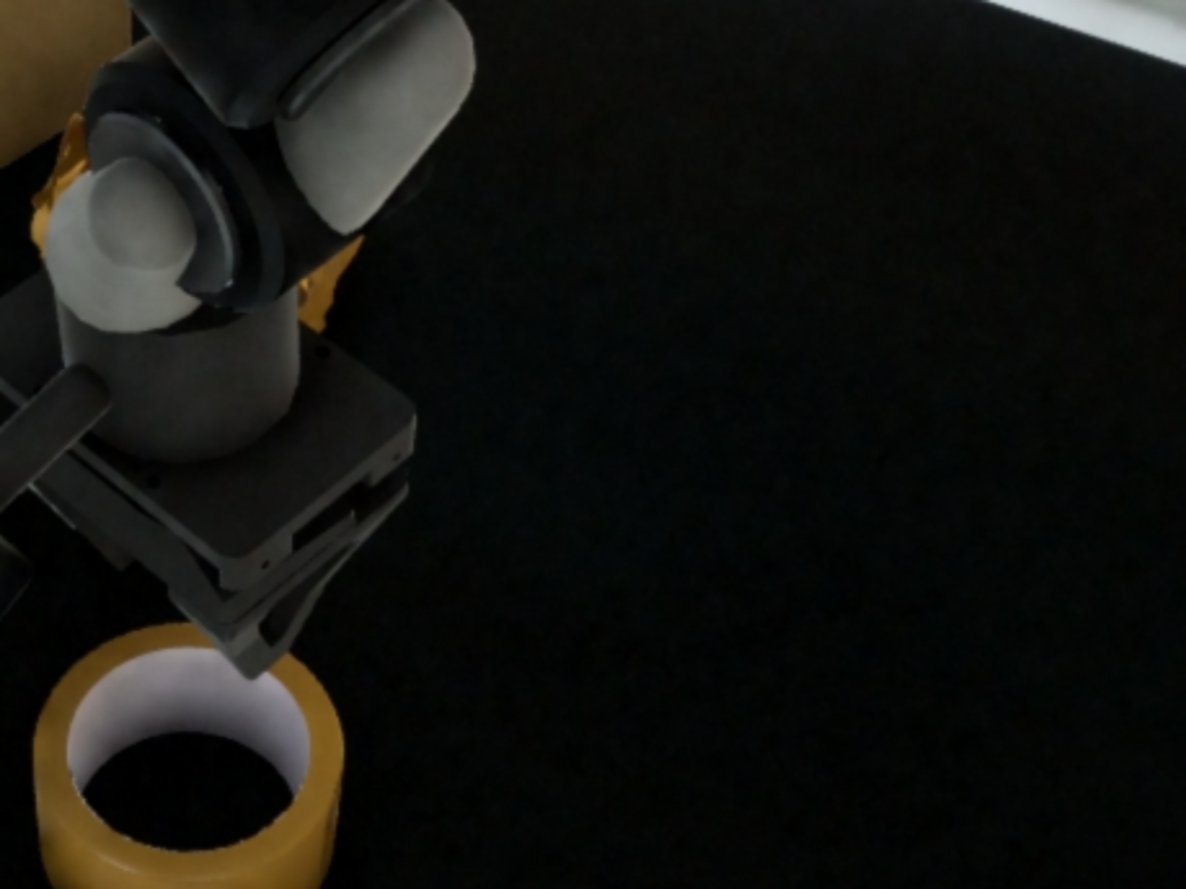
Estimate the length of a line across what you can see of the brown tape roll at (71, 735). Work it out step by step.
True size ≈ 9.2 cm
Edges: (36, 792), (341, 792)
Size in the image = 341 − 36 = 305 px
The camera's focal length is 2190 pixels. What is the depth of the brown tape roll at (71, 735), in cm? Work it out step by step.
Distance from the camera = focal length × true size / size in the image = 2190 × 9.2 / 305 = 66.1 cm
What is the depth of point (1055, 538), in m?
0.81
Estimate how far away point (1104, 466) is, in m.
0.83
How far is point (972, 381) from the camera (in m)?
0.86
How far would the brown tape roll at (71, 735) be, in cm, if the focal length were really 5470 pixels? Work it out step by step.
Distance from the camera = focal length × true size / size in the image = 5470 × 9.2 / 305 = 165.0 cm
